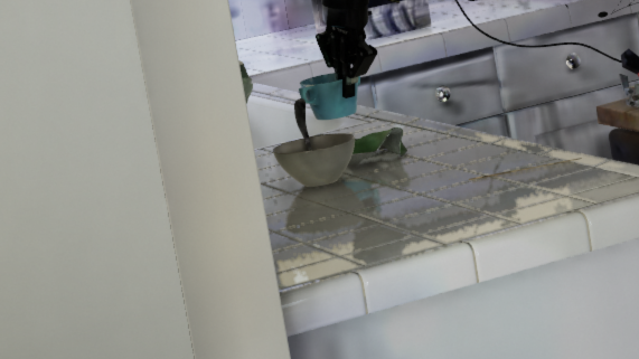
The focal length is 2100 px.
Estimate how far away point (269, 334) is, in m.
2.481
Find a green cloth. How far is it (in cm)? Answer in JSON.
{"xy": [396, 145], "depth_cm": 326.4}
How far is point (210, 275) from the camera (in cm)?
244.7
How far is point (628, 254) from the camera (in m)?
2.728
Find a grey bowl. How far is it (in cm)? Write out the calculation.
Position in the image: (327, 170)
Endpoints: (282, 166), (352, 154)
Apparent span = √((352 - 282)² + (166 - 154)²) = 71 px
Actual span ≈ 10.6 cm
Distance = focal length · actual span / apparent span = 2100 · 10.6 / 71 = 313.5 cm
